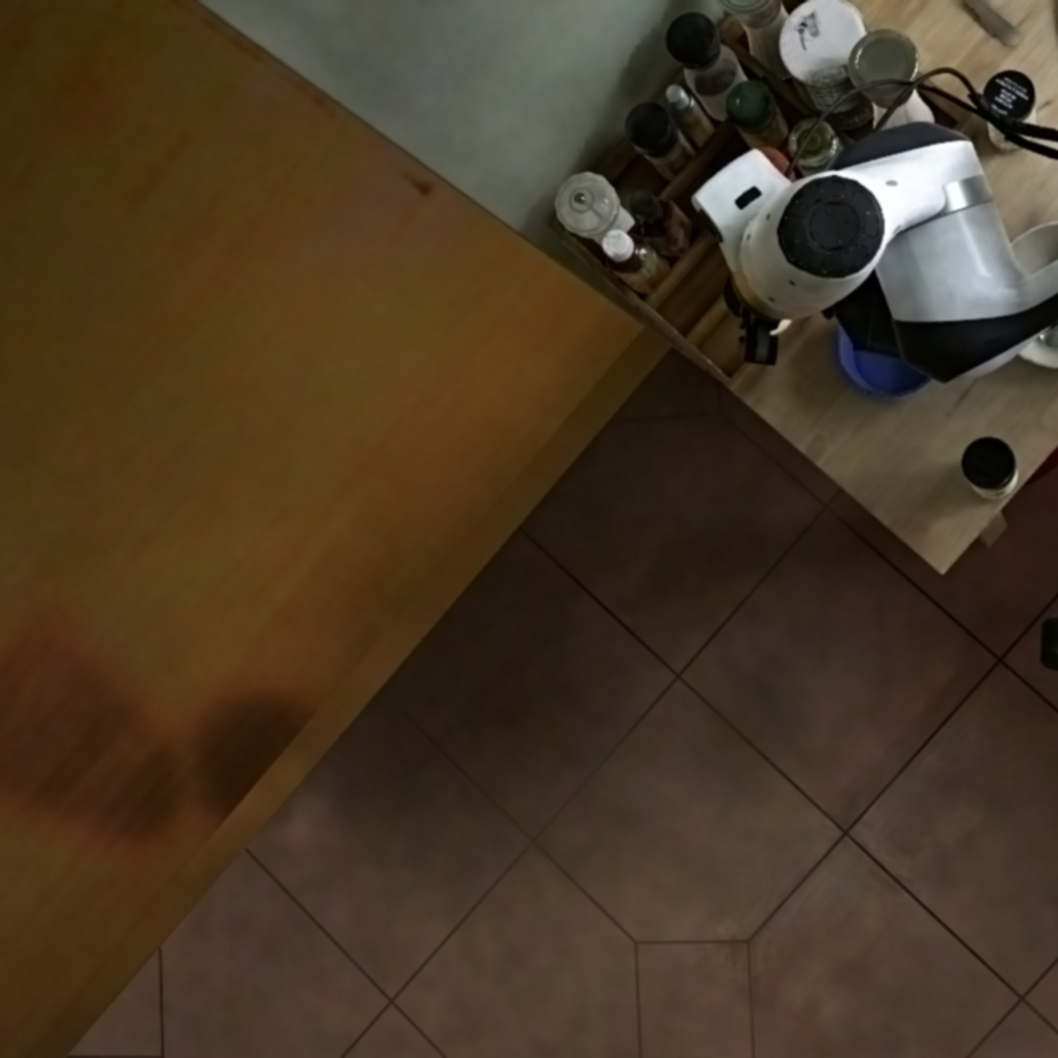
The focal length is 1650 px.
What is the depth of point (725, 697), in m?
2.632
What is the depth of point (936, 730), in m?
2.556
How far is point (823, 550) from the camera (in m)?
2.614
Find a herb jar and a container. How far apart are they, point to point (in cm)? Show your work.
Herb jar: at (748, 115), depth ≈ 161.1 cm
Container: at (591, 200), depth ≈ 161.6 cm
Difference across the image ≈ 17.5 cm
Depth difference = 161.6 - 161.1 = 0.5 cm
Total distance = √(difference across the image² + depth difference²) = √(17.5² + 0.5²) = 17.5 cm
